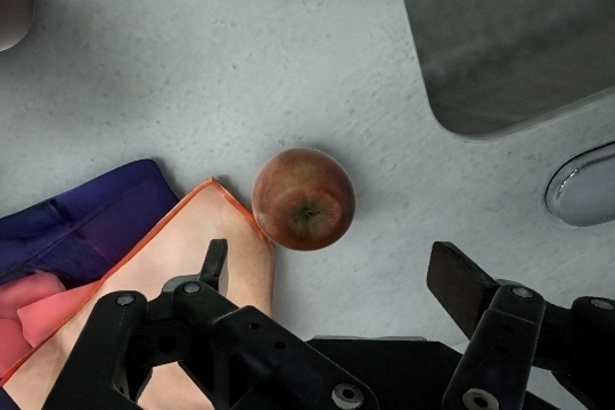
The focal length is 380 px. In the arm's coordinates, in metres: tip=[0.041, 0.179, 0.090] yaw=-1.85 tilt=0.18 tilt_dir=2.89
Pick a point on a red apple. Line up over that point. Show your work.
Red apple: pixel (302, 195)
Spot straight below the gripper: (311, 198)
Offset right in the picture ≈ -0.005 m
Offset up in the picture ≈ 0.003 m
Picture right, in the arm's axes = (cos(yaw), sin(yaw)) = (cos(-1.85), sin(-1.85)) = (-0.276, -0.961)
Picture up, in the arm's axes = (-sin(yaw), cos(yaw)) = (0.961, -0.276)
Move = offset right × picture right + offset up × picture up = -0.005 × (-0.276, -0.961) + 0.003 × (0.961, -0.276) = (0.004, 0.004) m
New position = tip + move = (0.041, 0.179) + (0.004, 0.004) = (0.045, 0.183) m
Distance to move = √(0.004² + 0.004²) = 0.006 m
Lined up to begin with (within 0.02 m)? 0.006 < 0.02, so yes
